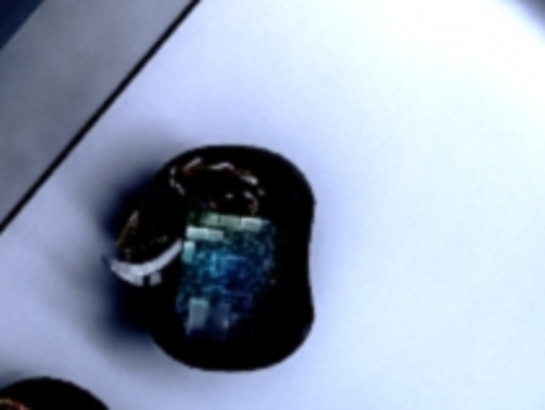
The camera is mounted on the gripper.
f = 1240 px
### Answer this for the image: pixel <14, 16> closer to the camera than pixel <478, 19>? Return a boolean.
true

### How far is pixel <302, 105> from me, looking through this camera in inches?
21 inches

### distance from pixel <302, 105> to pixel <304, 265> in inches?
3 inches

